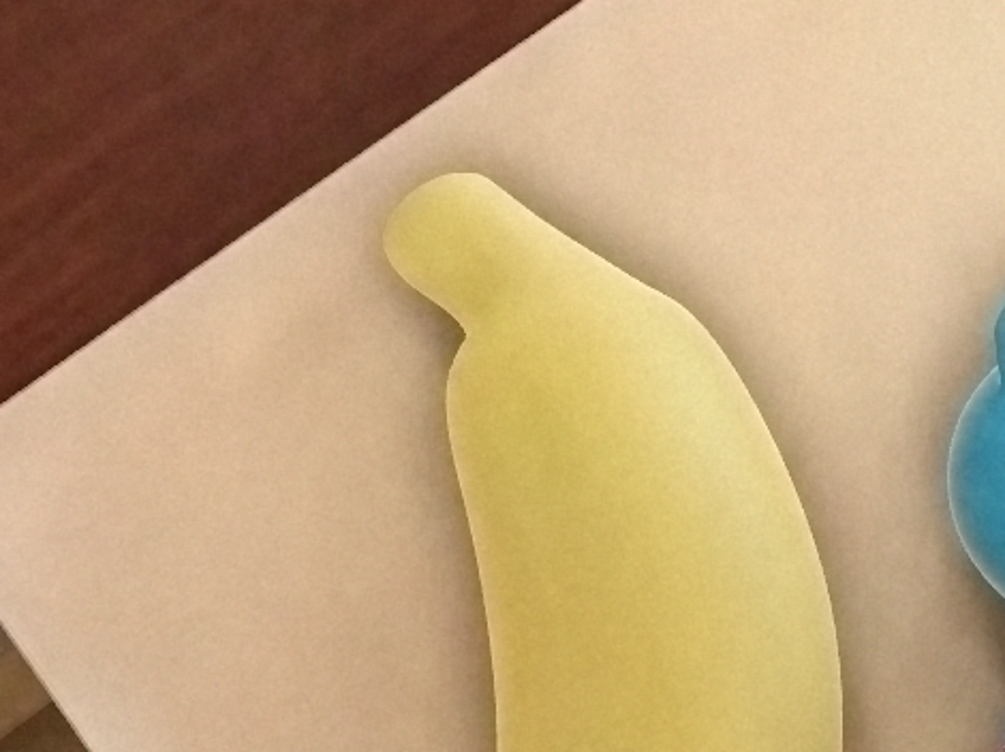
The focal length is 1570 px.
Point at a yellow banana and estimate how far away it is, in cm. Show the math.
Pixel: (657, 462)
Opposite edges: (489, 645), (827, 593)
Size in pixels = √((827 − 489)² + (645 − 593)²) = 342 px
True size ≈ 3.5 cm
Distance from the camera = focal length × true size / size in pixels = 1570 × 3.5 / 342 = 16.1 cm
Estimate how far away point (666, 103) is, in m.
0.196
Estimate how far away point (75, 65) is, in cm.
30.1
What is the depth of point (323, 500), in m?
0.186
